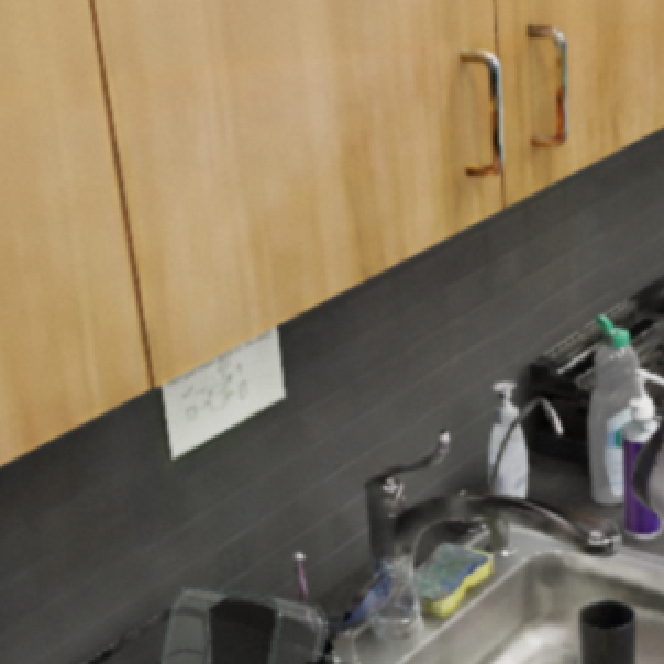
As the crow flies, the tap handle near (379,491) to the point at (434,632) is 19 cm.
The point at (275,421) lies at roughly 163 cm from the camera.
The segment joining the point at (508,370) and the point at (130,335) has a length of 106 cm.
